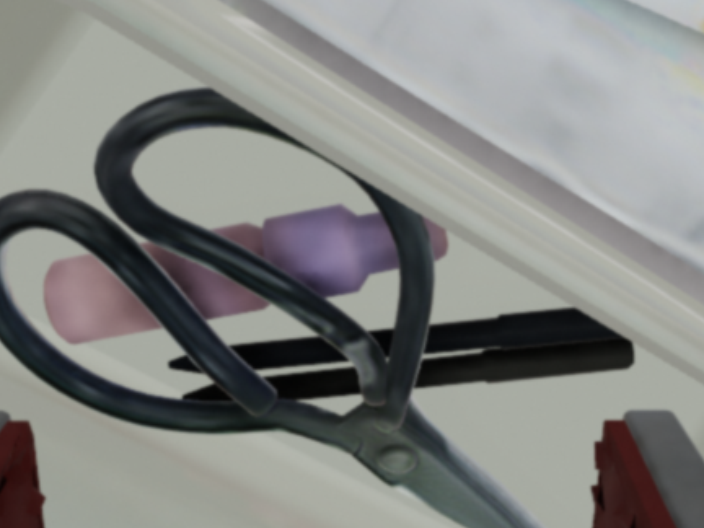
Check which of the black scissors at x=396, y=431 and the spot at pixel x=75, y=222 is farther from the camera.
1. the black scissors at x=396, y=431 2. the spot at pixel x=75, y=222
1.
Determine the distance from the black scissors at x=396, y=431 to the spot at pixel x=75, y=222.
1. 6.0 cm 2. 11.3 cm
2.
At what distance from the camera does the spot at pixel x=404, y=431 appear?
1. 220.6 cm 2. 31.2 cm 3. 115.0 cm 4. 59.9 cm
2.
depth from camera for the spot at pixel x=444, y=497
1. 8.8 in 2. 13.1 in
2.
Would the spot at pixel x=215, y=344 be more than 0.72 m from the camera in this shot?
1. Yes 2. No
2.
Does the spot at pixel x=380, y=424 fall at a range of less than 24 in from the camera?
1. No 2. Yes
2.
